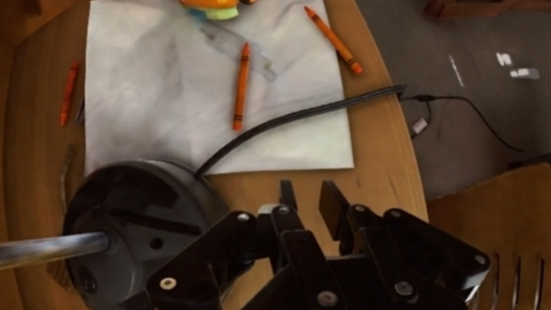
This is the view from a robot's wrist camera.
> From the hand camera, give the crayon at column 241, row 92's vertical offset from the gripper centerline. (Unit: millimetres) Reply in plain English.
Offset is 53 mm up.
> Say whether I should move up or down, in my camera's view, to point at the orange crayon at column 353, row 64. Reply in plain English.
I'd say up.
> How far in the gripper's pointing direction does the orange crayon at column 353, row 64 lie beyond the fingertips, in millimetres? Reply in plain English.
I'd say 92 mm.
> How far must the end effector travel sideways and vertically to aim directly at the spot at pixel column 60, row 122, in millimetres? Reply in plain English.
Move 287 mm left and 21 mm up to align with the spot at pixel column 60, row 122.
> Are you pointing at the spot at pixel column 314, row 98 closely enough that the miss is under 30 mm? (yes/no)
no
> how far is the black cord at column 302, row 114 in front of gripper along the direction its pointing
(Unit: millimetres) Reply in plain English.
Roughly 67 mm.
> Is the black cord at column 302, row 114 within 23 mm of the gripper's line of approach? (yes/no)
no
> Left or right: where is the orange crayon at column 353, row 64 relative to the jaws? Reply in plain English.
Right, no doubt.
